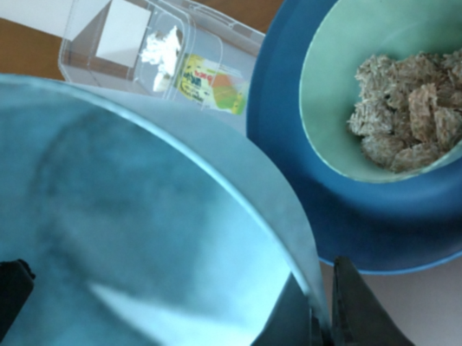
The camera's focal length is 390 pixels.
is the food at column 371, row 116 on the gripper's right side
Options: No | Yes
Yes
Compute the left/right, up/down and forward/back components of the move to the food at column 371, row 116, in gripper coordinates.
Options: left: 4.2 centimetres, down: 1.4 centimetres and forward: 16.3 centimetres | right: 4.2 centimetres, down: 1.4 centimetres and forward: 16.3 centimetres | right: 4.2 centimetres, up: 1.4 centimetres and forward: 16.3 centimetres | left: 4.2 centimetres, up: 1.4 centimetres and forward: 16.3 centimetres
right: 4.2 centimetres, down: 1.4 centimetres and forward: 16.3 centimetres
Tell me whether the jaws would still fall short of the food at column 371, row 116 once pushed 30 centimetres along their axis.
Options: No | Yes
No
